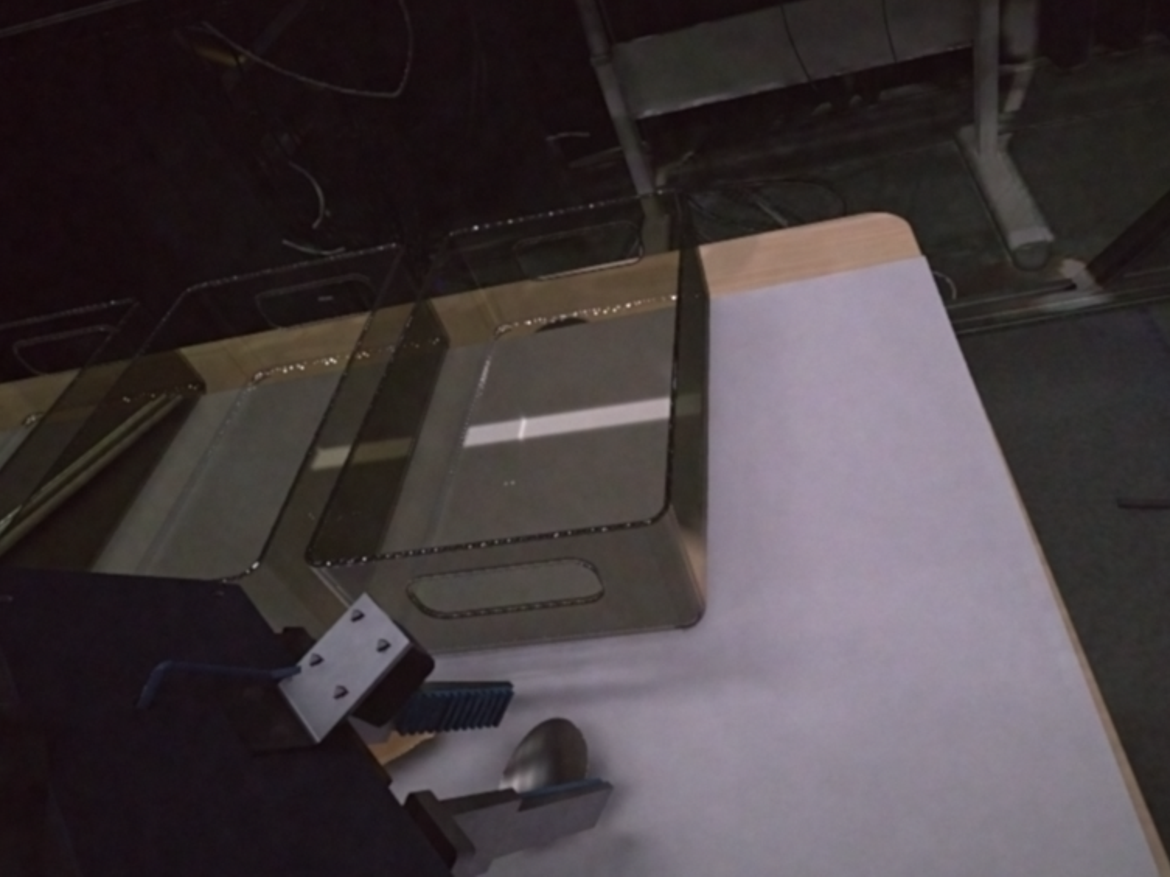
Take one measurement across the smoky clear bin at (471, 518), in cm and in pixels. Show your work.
Physical span ≈ 16.8 cm
Edge pixels: (362, 422), (708, 422)
Apparent span = 708 − 362 = 346 px
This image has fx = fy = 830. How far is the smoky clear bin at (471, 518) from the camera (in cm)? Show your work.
Depth = focal length × physical span ÷ apparent span = 830 × 16.8 ÷ 346 = 40.3 cm
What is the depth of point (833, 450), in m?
0.422
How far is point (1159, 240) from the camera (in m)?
1.274
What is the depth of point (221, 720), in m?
0.215
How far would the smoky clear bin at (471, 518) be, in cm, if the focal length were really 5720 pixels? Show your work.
Depth = focal length × physical span ÷ apparent span = 5720 × 16.8 ÷ 346 = 277.7 cm
